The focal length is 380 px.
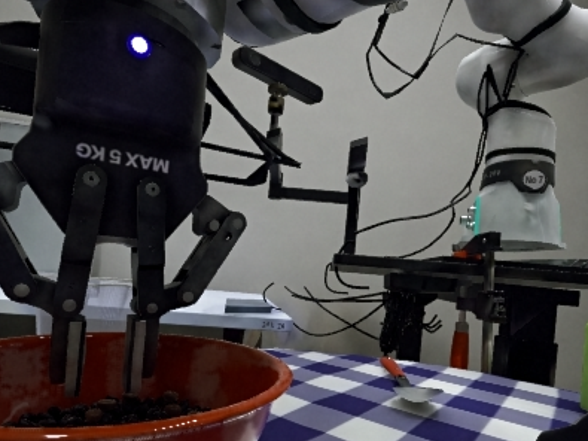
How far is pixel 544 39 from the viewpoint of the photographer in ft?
2.09

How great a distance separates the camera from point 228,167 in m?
1.61

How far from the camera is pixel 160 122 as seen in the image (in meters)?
0.18

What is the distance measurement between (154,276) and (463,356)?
489 mm

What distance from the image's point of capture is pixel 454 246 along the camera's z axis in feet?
2.01

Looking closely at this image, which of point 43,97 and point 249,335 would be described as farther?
point 249,335

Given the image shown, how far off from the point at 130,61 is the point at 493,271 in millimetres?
470

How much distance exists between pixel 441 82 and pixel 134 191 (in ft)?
6.17

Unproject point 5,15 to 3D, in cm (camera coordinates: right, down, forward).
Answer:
(-103.2, -71.8, 156.0)

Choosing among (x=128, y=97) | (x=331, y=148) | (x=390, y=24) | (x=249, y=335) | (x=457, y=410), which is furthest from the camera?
(x=390, y=24)

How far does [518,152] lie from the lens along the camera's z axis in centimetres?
65.6

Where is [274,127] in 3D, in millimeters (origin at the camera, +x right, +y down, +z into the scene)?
(-30, -155, 694)

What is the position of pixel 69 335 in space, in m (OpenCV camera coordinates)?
(-0.103, 0.054, 0.178)

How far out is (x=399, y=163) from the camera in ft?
5.69

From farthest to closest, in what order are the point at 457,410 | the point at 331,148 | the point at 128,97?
the point at 331,148, the point at 457,410, the point at 128,97

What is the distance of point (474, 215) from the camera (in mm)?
720

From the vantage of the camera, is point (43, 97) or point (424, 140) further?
point (424, 140)

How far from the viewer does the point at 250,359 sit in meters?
0.23

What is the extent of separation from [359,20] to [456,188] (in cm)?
84.8

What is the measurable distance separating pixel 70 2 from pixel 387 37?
1.83 meters

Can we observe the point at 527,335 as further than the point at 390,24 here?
No

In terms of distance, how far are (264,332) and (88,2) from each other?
4.877 feet

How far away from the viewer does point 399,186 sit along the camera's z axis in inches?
67.79
